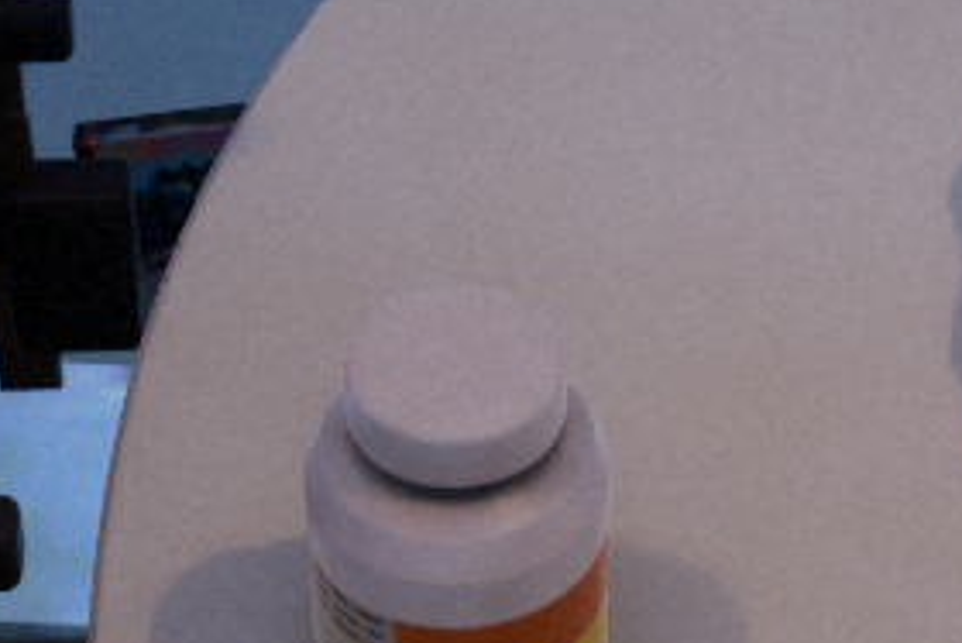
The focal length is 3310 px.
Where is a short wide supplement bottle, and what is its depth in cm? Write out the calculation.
Location: (520, 637)
Endpoints: (313, 589), (607, 580)
Span in the image = √((607 − 313)² + (589 − 580)²) = 294 px
Physical span ≈ 5.6 cm
Depth = focal length × physical span ÷ span in the image = 3310 × 5.6 ÷ 294 = 63.0 cm
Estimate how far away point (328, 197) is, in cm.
77.7
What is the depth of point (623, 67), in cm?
81.9
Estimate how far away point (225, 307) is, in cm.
74.8
